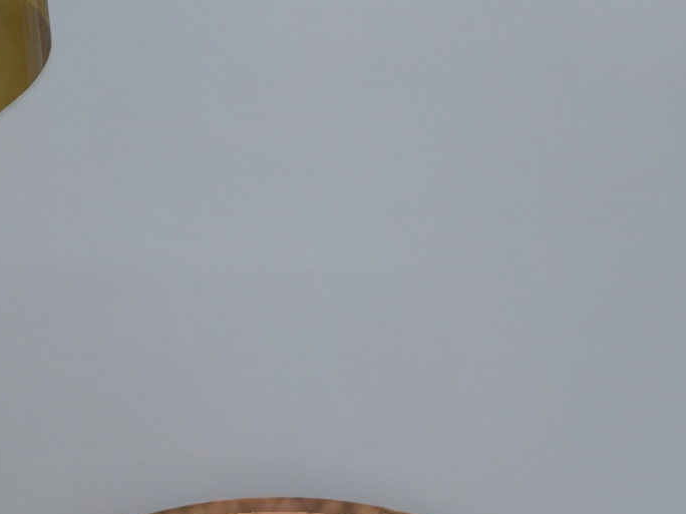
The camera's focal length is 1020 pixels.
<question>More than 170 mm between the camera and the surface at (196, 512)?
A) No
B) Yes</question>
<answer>A</answer>
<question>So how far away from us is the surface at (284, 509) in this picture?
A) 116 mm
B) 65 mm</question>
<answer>A</answer>
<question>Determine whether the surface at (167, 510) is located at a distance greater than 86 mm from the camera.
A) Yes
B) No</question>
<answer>A</answer>
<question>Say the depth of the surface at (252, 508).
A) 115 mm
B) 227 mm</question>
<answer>A</answer>
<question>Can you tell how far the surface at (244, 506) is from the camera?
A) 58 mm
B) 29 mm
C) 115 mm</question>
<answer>C</answer>
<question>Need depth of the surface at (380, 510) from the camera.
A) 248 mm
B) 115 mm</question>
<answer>B</answer>
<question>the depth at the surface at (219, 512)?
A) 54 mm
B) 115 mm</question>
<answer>B</answer>
